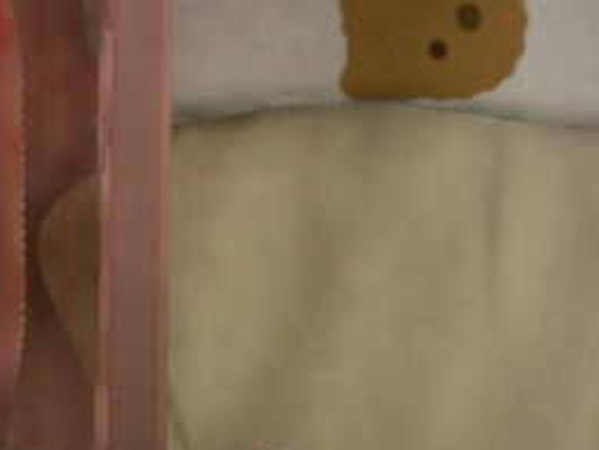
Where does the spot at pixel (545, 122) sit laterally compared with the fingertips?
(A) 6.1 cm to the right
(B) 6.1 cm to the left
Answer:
(A)
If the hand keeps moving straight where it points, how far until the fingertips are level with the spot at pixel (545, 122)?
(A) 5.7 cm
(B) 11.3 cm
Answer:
(A)
